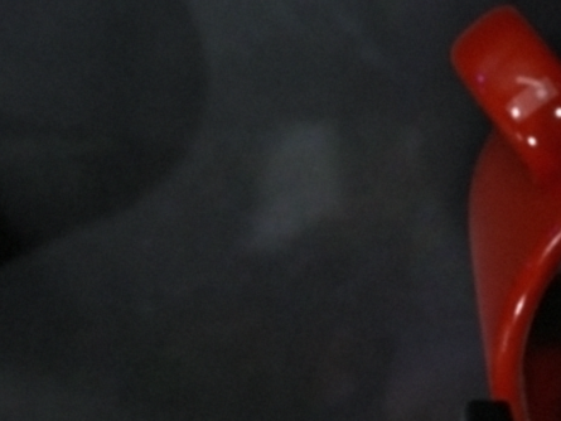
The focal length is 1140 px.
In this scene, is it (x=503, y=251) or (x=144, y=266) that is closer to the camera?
(x=503, y=251)

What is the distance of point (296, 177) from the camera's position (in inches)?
10.89

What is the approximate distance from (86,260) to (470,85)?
0.383ft

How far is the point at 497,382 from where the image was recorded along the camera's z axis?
0.678 feet

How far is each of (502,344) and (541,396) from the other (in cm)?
4.5

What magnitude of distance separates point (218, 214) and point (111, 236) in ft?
0.089

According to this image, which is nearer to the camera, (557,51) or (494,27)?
(494,27)

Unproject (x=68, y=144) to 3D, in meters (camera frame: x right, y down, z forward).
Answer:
(-0.051, -0.016, 0.273)

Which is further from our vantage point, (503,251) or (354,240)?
(354,240)

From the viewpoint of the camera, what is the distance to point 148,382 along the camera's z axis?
300 millimetres

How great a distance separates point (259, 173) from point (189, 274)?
33 mm

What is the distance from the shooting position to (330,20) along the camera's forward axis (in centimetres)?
26.1

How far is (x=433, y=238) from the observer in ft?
0.930

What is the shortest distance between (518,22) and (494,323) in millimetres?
57

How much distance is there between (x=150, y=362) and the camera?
0.297 m

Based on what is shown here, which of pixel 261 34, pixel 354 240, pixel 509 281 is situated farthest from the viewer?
pixel 354 240

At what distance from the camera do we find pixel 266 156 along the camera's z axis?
274 mm

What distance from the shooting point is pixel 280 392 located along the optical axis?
30.2 cm

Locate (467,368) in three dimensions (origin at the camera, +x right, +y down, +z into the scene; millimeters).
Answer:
(49, 42, 299)

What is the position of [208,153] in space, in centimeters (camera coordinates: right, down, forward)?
(-1.7, -1.4, 27.4)

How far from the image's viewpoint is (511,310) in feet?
0.658

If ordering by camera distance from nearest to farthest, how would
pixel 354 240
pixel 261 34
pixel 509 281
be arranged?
pixel 509 281, pixel 261 34, pixel 354 240

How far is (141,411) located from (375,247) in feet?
0.253
